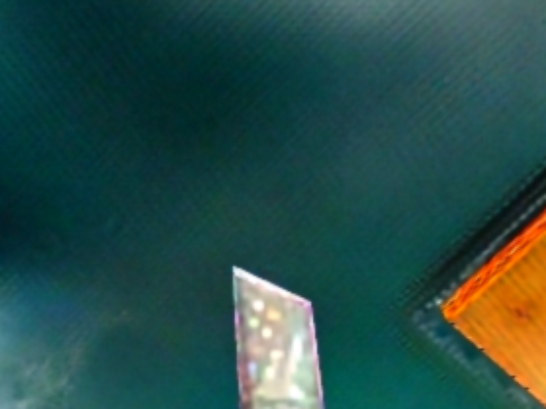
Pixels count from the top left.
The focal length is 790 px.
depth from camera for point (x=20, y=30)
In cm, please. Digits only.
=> 19
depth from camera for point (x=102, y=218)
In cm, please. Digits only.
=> 20
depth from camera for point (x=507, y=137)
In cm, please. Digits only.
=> 20
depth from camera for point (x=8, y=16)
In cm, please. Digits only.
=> 19
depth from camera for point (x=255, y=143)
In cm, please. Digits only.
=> 20
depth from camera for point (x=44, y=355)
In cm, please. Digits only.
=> 22
